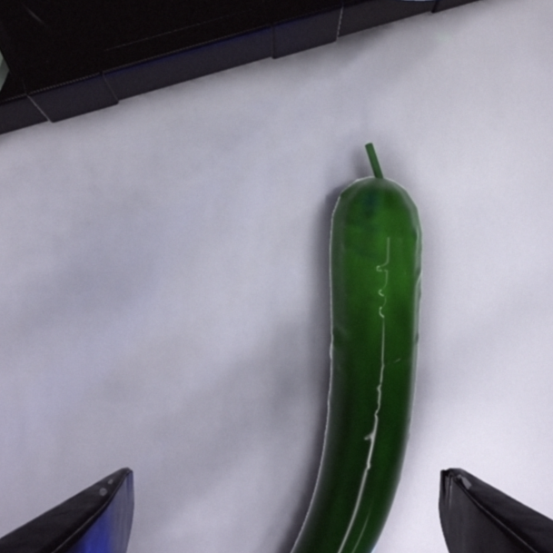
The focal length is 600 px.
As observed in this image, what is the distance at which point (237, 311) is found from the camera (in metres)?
0.206

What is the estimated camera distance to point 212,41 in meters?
0.201

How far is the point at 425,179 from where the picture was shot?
0.215 metres

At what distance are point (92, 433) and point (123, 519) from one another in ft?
0.341

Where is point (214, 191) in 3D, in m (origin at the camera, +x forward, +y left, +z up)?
(0.214, 0.022, 0.031)

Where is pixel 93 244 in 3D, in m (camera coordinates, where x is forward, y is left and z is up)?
(0.210, 0.064, 0.011)

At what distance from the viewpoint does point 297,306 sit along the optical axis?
20.6cm

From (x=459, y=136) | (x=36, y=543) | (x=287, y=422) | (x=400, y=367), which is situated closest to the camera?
(x=36, y=543)

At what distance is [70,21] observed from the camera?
0.222 metres

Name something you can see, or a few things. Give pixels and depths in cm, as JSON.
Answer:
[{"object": "green vegetable", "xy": [380, 255], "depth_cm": 17.8}]

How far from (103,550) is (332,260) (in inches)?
4.63

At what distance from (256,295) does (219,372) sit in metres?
0.029

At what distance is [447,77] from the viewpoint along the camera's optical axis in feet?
0.732

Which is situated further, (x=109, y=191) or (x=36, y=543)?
(x=109, y=191)

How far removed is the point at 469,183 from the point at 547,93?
0.156ft

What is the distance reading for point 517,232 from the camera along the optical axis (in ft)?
0.693

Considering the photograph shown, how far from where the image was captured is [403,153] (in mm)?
217

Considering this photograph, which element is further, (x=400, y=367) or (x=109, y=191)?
(x=109, y=191)
